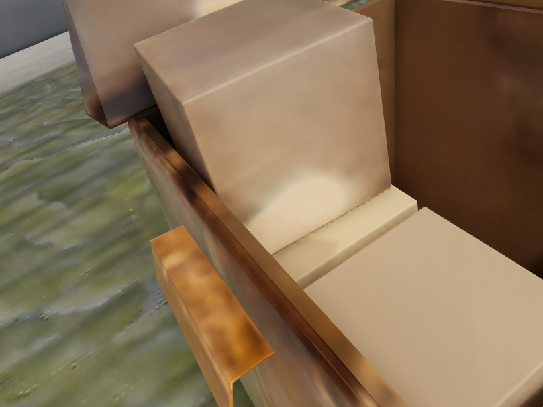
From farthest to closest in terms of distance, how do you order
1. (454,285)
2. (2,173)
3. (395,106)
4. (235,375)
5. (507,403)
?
(2,173) → (395,106) → (454,285) → (507,403) → (235,375)

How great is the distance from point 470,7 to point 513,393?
0.460 ft

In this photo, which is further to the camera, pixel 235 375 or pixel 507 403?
pixel 507 403

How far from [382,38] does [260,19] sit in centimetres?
8.7

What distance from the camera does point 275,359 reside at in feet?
0.39

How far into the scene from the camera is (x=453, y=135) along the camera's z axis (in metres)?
0.21

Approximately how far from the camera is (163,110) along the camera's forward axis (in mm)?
162

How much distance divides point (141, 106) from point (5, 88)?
612mm

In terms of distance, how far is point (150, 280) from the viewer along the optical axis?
0.32 meters

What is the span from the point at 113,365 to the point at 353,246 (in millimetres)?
186

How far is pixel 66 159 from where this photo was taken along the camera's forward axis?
0.48 meters

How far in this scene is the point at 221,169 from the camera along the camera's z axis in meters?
0.13

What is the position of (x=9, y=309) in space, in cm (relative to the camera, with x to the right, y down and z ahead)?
(-17.3, 7.0, 33.4)

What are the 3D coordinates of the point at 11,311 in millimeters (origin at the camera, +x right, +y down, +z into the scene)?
(-171, 71, 333)

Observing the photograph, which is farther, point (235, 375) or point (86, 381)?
point (86, 381)

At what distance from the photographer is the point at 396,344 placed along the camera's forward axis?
119 mm

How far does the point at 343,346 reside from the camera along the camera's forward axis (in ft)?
0.28
